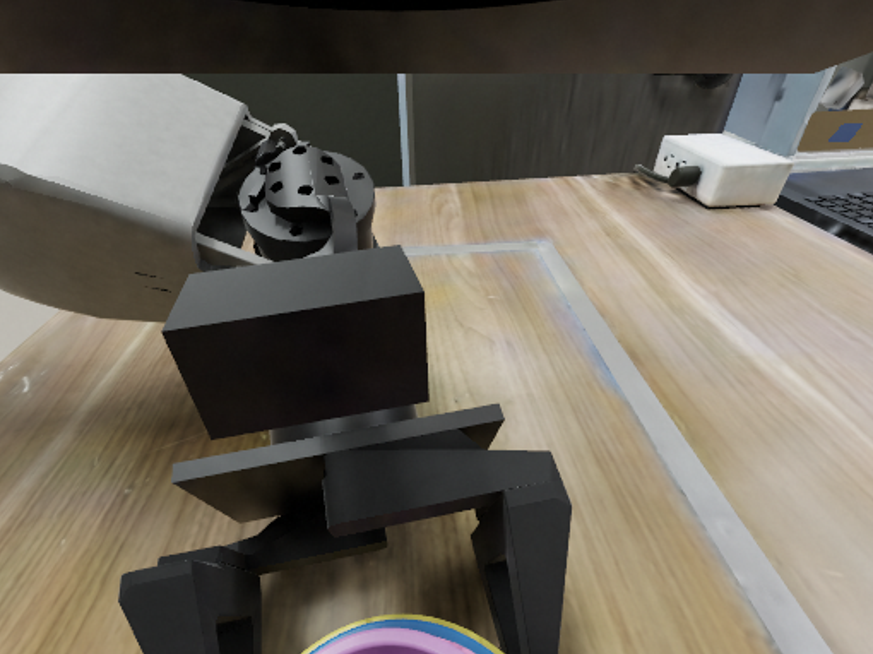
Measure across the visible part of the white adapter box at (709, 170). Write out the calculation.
Physical size: about 14.9 cm
Edge pixels: (659, 151), (778, 196)
Apparent size = sqrt((778 - 659)^2 + (196 - 151)^2) = 127 px
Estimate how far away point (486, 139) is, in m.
1.478
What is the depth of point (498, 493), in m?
0.131
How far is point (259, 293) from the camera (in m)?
0.077
